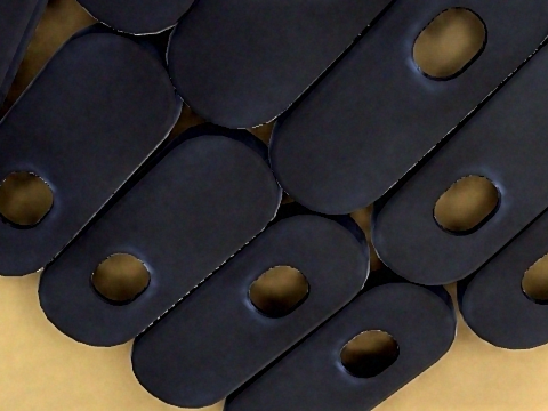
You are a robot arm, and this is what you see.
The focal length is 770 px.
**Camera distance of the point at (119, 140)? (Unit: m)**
The camera is 0.116 meters from the point at (119, 140).

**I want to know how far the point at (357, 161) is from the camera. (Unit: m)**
That's 0.115 meters.

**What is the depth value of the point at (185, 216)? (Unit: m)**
Roughly 0.121 meters from the viewpoint.

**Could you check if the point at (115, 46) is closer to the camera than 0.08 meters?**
Nope.

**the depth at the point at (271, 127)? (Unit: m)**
0.119 meters.

